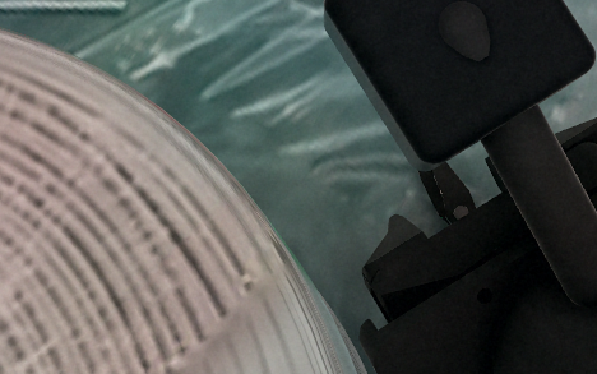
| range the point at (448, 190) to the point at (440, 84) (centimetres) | 16.1 |
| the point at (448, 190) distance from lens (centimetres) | 33.6 |
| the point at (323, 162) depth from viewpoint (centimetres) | 35.6 |
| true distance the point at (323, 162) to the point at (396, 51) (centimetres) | 17.8 |
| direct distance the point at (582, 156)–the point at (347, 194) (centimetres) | 13.1 |
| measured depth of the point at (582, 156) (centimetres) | 23.1 |
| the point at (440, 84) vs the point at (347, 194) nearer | point at (440, 84) |
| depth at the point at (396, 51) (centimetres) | 17.9 |
